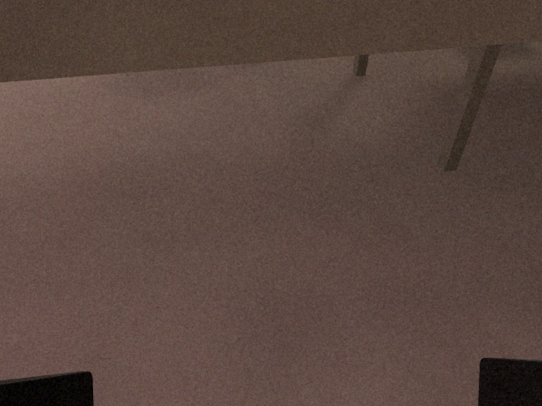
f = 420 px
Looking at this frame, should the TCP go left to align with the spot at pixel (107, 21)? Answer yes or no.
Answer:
yes
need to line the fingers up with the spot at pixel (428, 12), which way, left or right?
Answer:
right
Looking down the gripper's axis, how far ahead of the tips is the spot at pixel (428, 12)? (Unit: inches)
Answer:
2.7 inches
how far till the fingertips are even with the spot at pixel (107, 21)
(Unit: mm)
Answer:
49 millimeters
